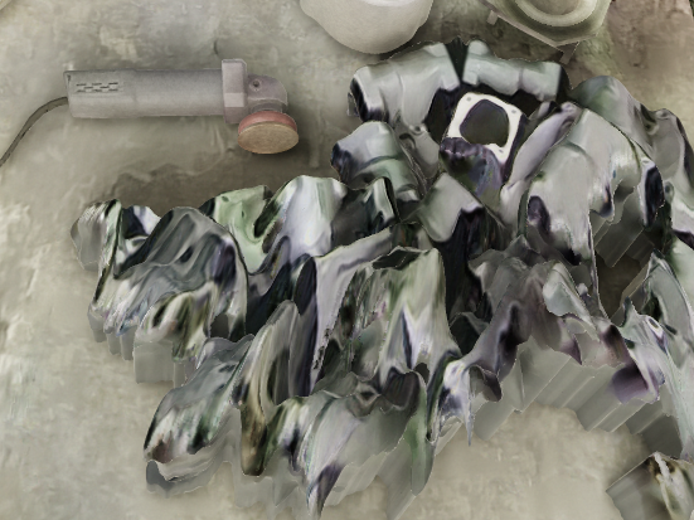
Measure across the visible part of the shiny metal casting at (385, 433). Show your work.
Physical span ≈ 19.8 cm
Edges: (291, 459), (479, 408)
Span in the image = √((479 − 291)² + (459 − 408)²) = 195 px
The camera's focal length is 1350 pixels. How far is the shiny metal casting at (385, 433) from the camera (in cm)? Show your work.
Depth = focal length × physical span / span in the image = 1350 × 19.8 / 195 = 137.1 cm
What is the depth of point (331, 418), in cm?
135.6
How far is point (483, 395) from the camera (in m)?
1.373
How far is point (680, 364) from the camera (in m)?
1.567
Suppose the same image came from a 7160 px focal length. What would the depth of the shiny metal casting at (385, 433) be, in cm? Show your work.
Depth = focal length × physical span / span in the image = 7160 × 19.8 / 195 = 727.0 cm
